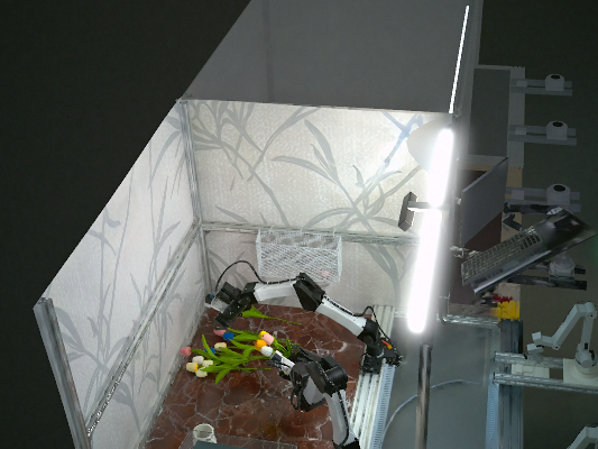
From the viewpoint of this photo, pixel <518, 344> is 3.5 m away.
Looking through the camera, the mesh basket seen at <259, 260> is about 3.7 m away.
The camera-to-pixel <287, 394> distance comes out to 3.4 m.
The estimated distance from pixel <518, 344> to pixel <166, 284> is 1.4 m.
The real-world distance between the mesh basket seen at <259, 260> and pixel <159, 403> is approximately 0.7 m.
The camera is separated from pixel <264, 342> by 3.2 m.
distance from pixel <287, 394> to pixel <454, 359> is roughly 0.7 m
